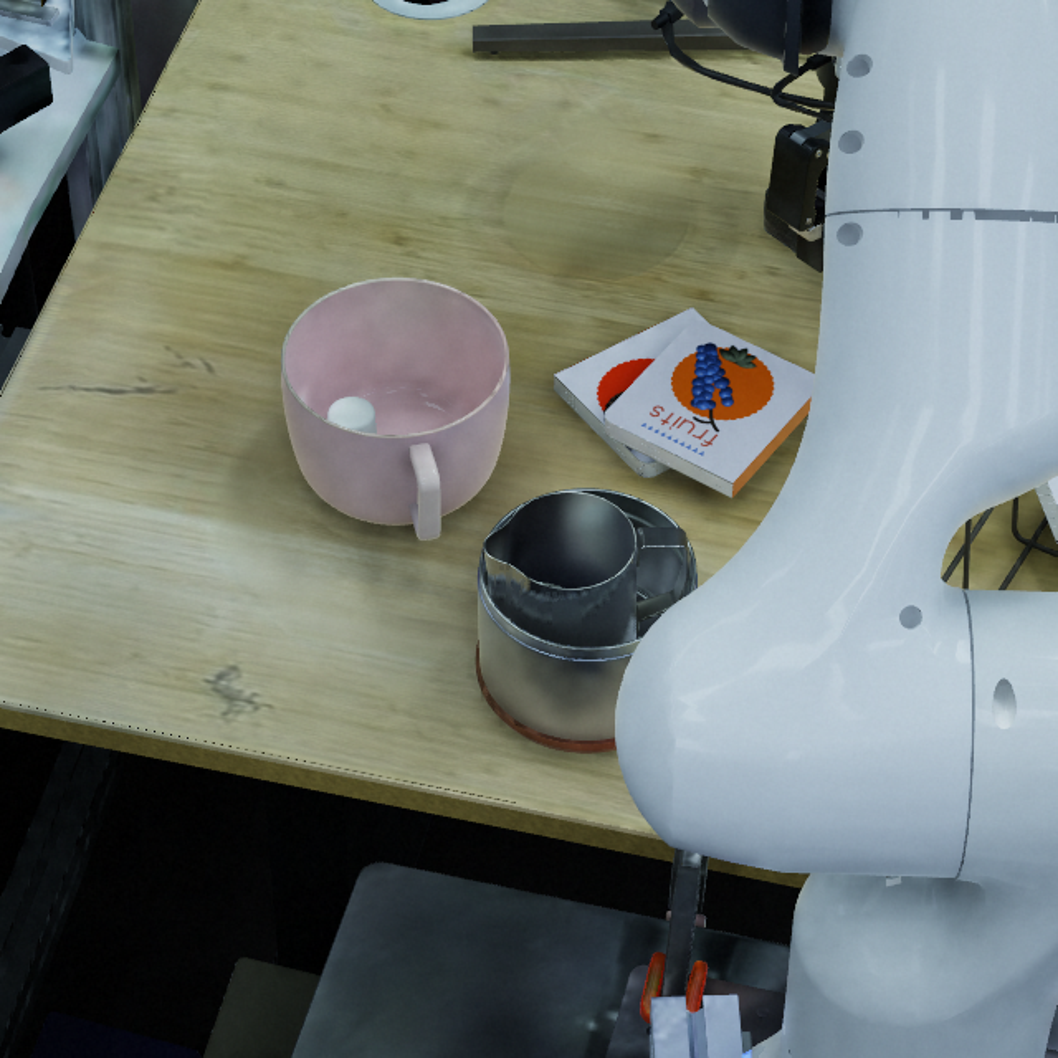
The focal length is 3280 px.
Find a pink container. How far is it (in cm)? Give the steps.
Position in the image: (443, 359)
Edges: (395, 277), (395, 525)
Size in pixels = 525 - 277 = 248 px
Actual size ≈ 14.3 cm
Distance from the camera = focal length × actual size / size in pixels = 3280 × 14.3 / 248 = 189.1 cm
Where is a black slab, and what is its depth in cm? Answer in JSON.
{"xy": [503, 35], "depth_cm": 210.7}
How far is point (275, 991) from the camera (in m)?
2.30
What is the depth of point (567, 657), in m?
1.67
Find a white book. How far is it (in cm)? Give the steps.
Position in the image: (716, 420)
Edges: (643, 372), (783, 441)
Size in pixels = √((783 - 643)² + (441 - 372)²) = 156 px
Actual size ≈ 9.1 cm
Distance from the camera = focal length × actual size / size in pixels = 3280 × 9.1 / 156 = 191.3 cm
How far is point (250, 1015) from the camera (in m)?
2.29
